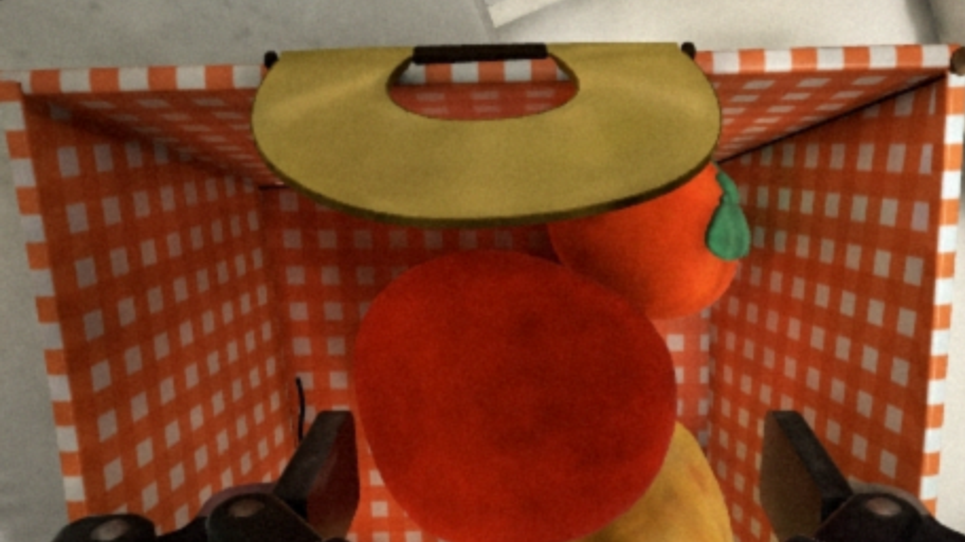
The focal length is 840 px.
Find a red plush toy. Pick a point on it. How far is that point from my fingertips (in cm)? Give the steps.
Where the fingertips would meet: at (557, 424), depth ≈ 19.0 cm
Red plush toy: at (561, 416), depth ≈ 17.7 cm
Ahead = object depth - fingertip depth = 17.7 - 19.0 = -1.3 cm
Right of the fingertips ≈ 0.1 cm
Down from the fingertips ≈ -0.3 cm
Distance = sqrt(ahead^2 + right^2 + down^2) = sqrt((-1.3)^2 + 0.1^2 + (-0.3)^2) = 1.3 cm
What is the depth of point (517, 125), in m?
0.140
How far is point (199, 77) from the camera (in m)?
0.152
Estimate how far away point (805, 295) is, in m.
0.215
